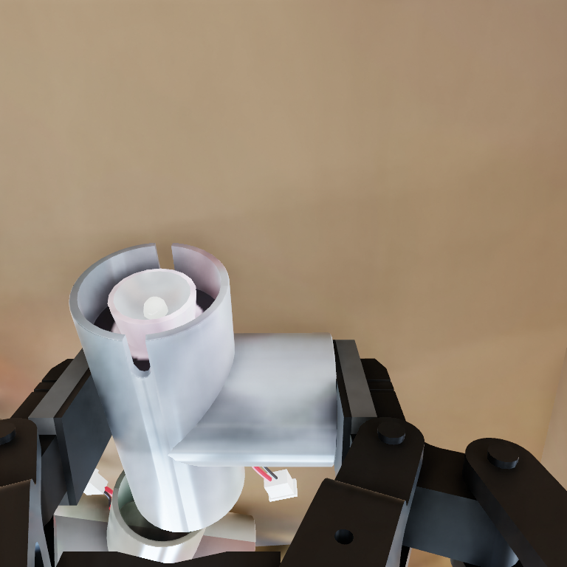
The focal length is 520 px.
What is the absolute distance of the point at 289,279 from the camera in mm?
136

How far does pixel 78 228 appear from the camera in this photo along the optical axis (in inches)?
4.95

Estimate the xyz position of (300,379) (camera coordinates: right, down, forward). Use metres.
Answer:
(0.004, 0.021, 0.117)

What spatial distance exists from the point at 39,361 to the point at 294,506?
0.11 meters

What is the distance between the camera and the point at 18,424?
9.9 centimetres

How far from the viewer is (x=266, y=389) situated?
0.12m

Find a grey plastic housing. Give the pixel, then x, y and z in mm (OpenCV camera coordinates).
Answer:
(170,445), at (-25, 36, 117)

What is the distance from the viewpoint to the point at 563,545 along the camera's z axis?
73 millimetres

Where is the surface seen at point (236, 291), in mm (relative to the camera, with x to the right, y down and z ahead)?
(-12, 2, 138)

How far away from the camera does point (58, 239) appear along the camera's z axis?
5.03 inches

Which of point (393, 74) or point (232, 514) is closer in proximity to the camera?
point (393, 74)

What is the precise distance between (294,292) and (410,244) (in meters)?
0.03

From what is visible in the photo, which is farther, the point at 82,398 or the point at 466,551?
the point at 82,398

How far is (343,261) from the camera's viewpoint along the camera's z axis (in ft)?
0.43

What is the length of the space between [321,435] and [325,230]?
0.05 meters

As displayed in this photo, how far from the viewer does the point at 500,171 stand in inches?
4.59

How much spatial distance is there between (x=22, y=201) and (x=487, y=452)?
0.365ft

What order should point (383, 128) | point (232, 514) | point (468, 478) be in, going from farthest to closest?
1. point (232, 514)
2. point (383, 128)
3. point (468, 478)
